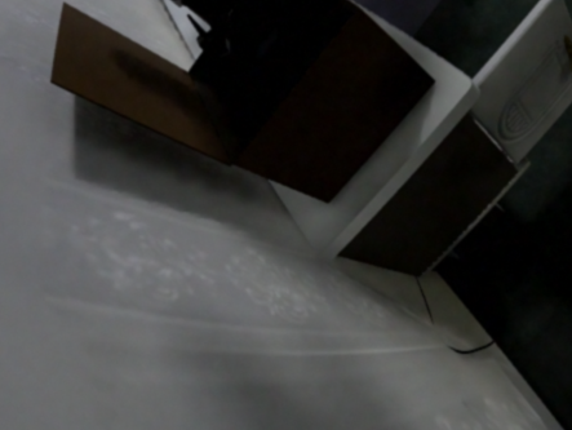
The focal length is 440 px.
the cabinet door near (542, 61) z-depth: 0.592 m
the point at (3, 314)–the point at (105, 67) distance: 0.335 m
which nearer the point at (505, 428) or the point at (105, 67): the point at (105, 67)
the brown cardboard box near (286, 143) depth value: 0.547 m
